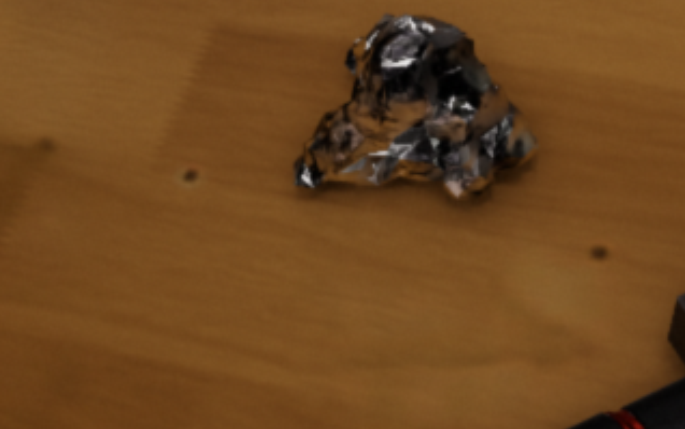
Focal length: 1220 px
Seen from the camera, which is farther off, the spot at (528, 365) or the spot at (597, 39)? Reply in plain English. From the camera's viewpoint, the farther of the spot at (528, 365) and the spot at (597, 39) is the spot at (597, 39).
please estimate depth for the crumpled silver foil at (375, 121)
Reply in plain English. The crumpled silver foil at (375, 121) has a depth from the camera of 43.4 cm.
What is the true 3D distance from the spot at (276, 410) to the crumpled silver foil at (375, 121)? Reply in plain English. A straight line from the spot at (276, 410) to the crumpled silver foil at (375, 121) would be 10.7 cm long.
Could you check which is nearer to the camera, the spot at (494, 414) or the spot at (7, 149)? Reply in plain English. Out of the spot at (494, 414) and the spot at (7, 149), closest to the camera is the spot at (494, 414).
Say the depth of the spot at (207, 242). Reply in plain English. The estimated depth of the spot at (207, 242) from the camera is 46.1 cm.
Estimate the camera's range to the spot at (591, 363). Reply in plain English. The spot at (591, 363) is at a depth of 41.5 cm.
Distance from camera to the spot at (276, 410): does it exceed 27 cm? Yes
